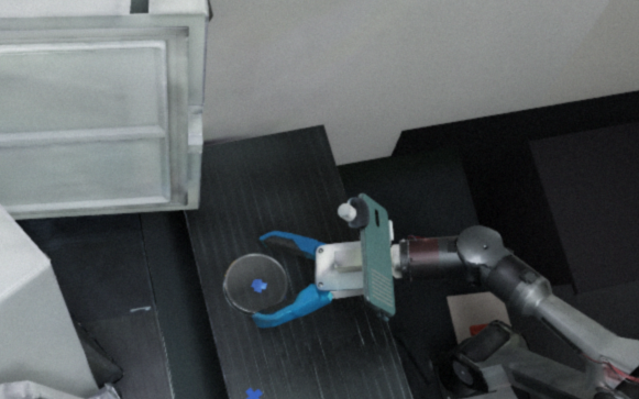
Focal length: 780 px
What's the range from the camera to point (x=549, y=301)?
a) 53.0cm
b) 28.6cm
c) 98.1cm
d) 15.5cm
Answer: c
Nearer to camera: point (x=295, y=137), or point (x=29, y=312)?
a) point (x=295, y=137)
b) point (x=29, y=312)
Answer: b
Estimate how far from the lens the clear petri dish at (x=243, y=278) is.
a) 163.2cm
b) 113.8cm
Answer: b
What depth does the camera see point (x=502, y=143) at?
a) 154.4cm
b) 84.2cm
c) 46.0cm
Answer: a
